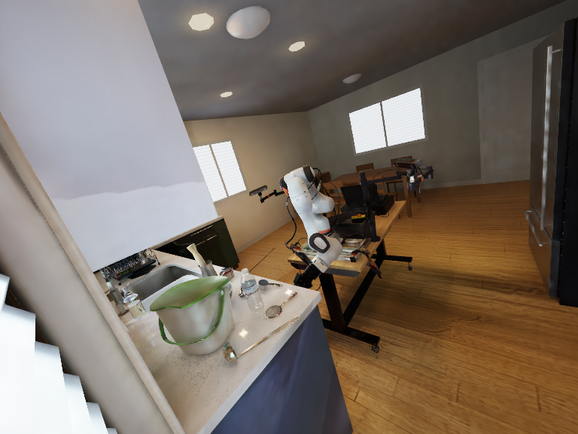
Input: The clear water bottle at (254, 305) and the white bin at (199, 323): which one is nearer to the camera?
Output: the white bin
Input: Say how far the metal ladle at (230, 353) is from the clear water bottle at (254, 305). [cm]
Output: 24 cm
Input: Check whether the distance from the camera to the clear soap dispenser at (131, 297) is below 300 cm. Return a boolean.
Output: true
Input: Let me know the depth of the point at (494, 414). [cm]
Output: 114 cm
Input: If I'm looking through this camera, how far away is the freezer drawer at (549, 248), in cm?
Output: 154 cm
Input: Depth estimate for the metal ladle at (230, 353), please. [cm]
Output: 72 cm
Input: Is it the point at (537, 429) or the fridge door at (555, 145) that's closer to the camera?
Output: the point at (537, 429)
